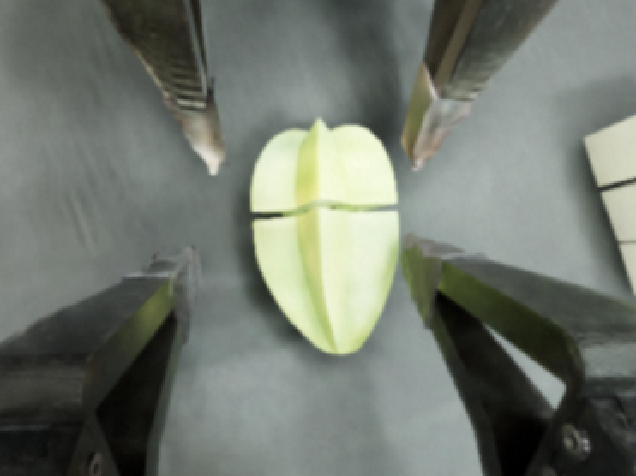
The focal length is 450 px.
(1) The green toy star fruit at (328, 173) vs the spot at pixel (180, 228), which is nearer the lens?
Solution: the green toy star fruit at (328, 173)
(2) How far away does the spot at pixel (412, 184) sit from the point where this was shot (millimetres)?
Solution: 187 millimetres
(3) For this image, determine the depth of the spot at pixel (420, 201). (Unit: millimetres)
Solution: 187 millimetres
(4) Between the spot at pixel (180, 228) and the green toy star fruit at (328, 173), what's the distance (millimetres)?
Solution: 68 millimetres
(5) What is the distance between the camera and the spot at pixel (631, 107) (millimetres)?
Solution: 200 millimetres
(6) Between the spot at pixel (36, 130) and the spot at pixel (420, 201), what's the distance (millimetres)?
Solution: 156 millimetres
